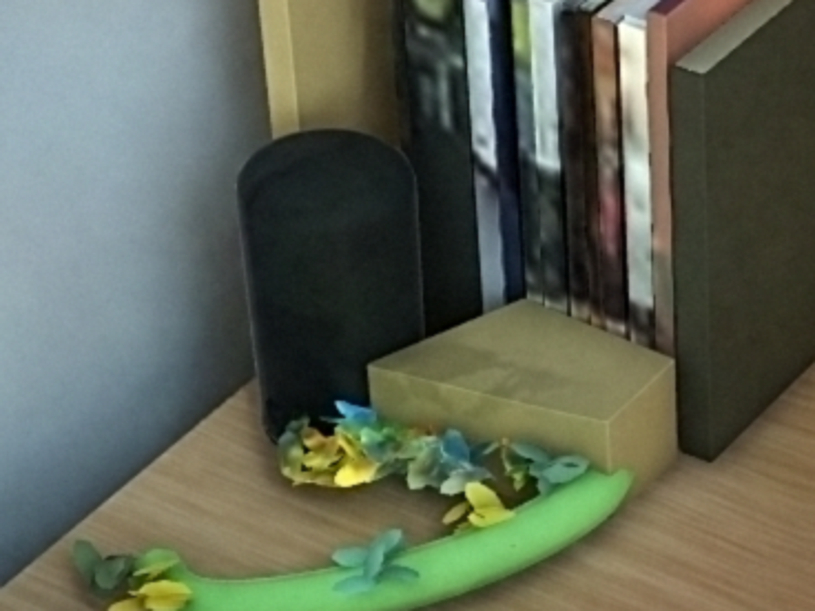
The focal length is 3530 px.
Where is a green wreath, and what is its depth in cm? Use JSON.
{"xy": [565, 503], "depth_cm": 183.9}
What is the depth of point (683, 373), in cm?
189.1
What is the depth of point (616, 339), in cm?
189.5
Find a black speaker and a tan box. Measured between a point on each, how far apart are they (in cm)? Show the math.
Black speaker: at (355, 209), depth ≈ 183.5 cm
Tan box: at (550, 370), depth ≈ 187.5 cm
Difference in the image plane ≈ 13.0 cm
Depth difference = 187.5 − 183.5 = 4.0 cm
Straight-line distance = √(difference in the image plane² + depth difference²) = √(13.0² + 4.0²) = 13.6 cm
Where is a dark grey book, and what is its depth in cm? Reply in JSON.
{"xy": [751, 96], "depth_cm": 182.9}
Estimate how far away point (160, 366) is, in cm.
207.0
